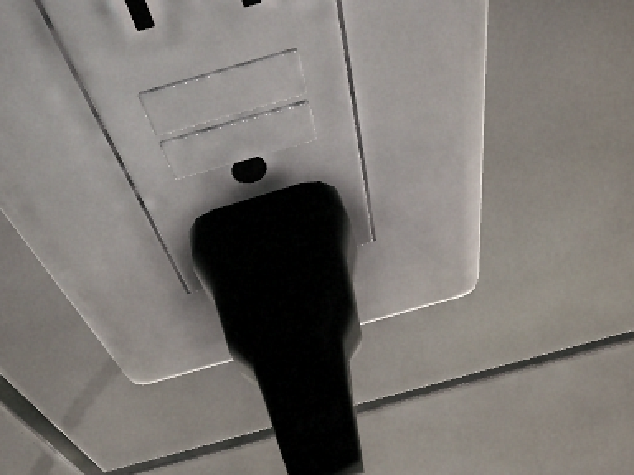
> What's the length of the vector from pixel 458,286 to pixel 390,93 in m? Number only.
0.050
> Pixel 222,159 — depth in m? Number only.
0.090
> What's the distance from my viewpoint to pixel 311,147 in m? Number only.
0.093
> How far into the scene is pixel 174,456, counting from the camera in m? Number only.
0.173
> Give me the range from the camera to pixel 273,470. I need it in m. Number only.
0.190
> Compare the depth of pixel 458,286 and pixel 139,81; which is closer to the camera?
pixel 139,81
